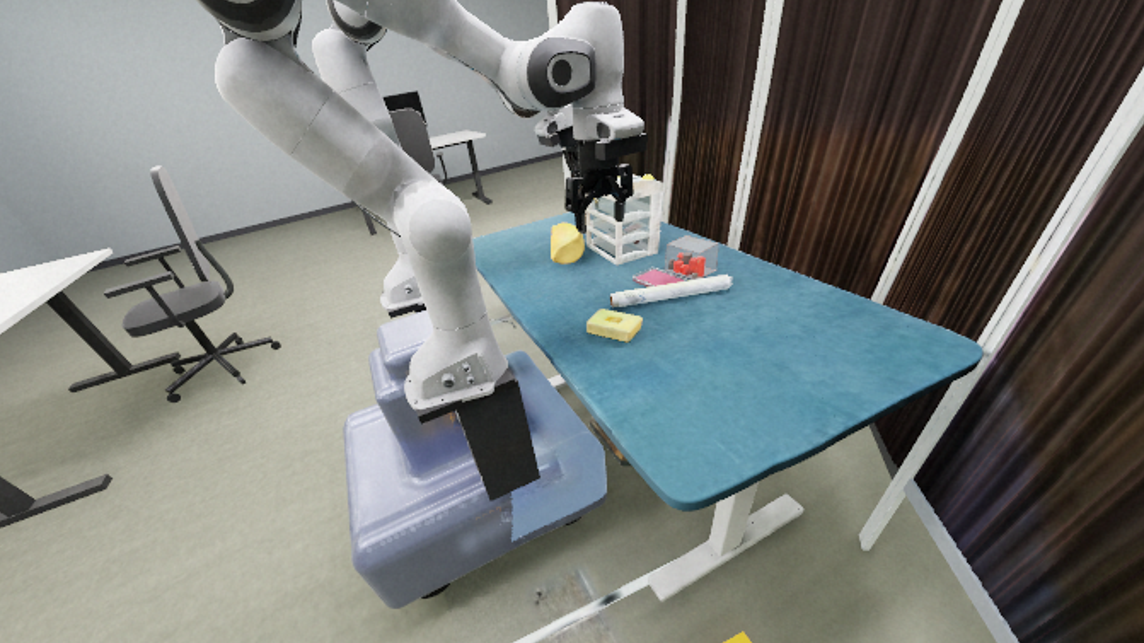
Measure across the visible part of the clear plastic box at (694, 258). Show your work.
Actual size ~ 14.1 cm
Endpoints: (666, 251), (717, 264)
Size in pixels = sqrt((717 - 666)**2 + (264 - 251)**2) = 53 px
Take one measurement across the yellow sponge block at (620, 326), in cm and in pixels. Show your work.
Actual size ~ 11.9 cm
Endpoints: (588, 320), (639, 330)
Size in pixels = sqrt((639 - 588)**2 + (330 - 320)**2) = 52 px
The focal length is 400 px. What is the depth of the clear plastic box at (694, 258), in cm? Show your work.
Distance from the camera = focal length * actual size / size in pixels = 400 * 14.1 / 53 = 106.4 cm
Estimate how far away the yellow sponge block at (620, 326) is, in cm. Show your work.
Distance from the camera = focal length * actual size / size in pixels = 400 * 11.9 / 52 = 91.5 cm
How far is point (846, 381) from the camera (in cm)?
71.6
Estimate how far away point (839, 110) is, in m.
1.112
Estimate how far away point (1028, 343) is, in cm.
69.1
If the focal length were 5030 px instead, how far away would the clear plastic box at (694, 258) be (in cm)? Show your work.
Distance from the camera = focal length * actual size / size in pixels = 5030 * 14.1 / 53 = 1338.2 cm
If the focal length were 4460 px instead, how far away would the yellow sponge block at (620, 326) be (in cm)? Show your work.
Distance from the camera = focal length * actual size / size in pixels = 4460 * 11.9 / 52 = 1020.7 cm
